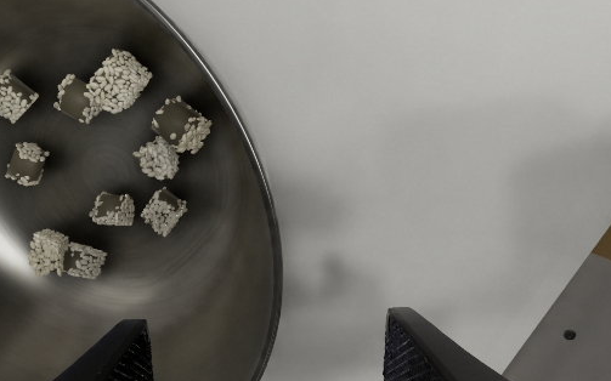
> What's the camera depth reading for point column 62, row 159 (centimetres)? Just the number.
25.8
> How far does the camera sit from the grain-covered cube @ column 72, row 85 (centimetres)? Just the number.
23.0
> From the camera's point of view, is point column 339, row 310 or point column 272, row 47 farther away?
point column 339, row 310
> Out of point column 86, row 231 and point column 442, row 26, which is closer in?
point column 442, row 26
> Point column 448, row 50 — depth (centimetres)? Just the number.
21.9
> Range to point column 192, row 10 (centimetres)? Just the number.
23.0
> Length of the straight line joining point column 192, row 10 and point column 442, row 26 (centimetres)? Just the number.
11.1
